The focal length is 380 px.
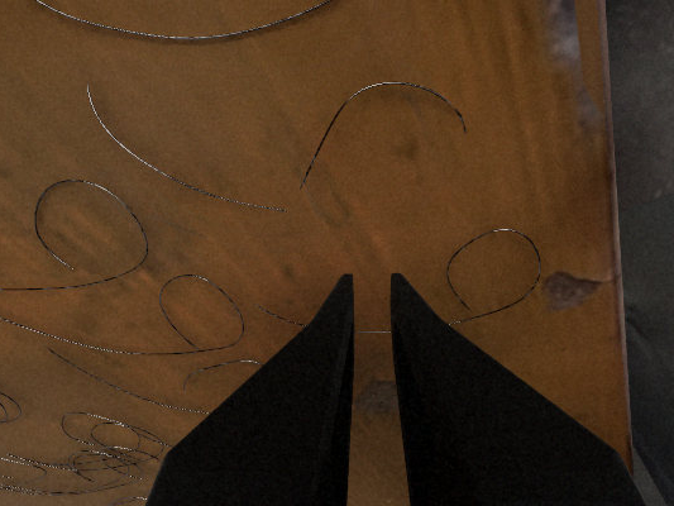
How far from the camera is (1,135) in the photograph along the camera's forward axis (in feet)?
0.46

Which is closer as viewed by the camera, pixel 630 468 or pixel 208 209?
pixel 208 209

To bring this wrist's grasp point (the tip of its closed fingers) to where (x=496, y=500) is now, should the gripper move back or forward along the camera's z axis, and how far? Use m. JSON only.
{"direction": "back", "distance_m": 0.079}

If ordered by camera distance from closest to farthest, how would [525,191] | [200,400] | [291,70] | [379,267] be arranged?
[291,70]
[525,191]
[379,267]
[200,400]

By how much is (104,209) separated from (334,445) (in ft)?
0.43

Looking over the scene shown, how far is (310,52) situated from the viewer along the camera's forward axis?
11.9cm

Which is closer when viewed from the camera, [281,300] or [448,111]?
[448,111]

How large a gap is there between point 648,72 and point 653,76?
0.01 meters

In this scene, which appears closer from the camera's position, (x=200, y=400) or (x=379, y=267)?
(x=379, y=267)

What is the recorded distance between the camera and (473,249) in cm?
16.0

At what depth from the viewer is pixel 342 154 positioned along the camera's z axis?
0.454ft

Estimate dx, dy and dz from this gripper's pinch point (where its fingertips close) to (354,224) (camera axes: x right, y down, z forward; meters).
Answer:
(-0.004, -0.023, 0.036)

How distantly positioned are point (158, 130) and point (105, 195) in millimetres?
39

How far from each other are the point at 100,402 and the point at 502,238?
0.25 m

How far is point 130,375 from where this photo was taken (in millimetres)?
225

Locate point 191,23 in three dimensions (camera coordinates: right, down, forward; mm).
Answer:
(-43, -69, 116)

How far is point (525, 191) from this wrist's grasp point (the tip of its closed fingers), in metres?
0.07

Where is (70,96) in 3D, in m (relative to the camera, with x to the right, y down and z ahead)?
(-0.089, -0.052, 0.132)

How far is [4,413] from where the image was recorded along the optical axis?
0.26 m

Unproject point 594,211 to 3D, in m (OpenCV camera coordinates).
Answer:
(0.101, -0.016, 0.146)

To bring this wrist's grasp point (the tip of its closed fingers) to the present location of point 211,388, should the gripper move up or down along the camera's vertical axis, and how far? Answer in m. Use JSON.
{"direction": "down", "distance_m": 0.069}

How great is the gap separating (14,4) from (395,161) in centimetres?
12.5

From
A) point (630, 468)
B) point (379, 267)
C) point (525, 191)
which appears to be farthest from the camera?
point (630, 468)

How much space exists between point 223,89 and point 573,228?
142mm

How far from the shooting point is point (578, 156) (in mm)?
134

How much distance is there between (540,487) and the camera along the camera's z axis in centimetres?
4.1

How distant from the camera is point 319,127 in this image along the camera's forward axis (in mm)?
133
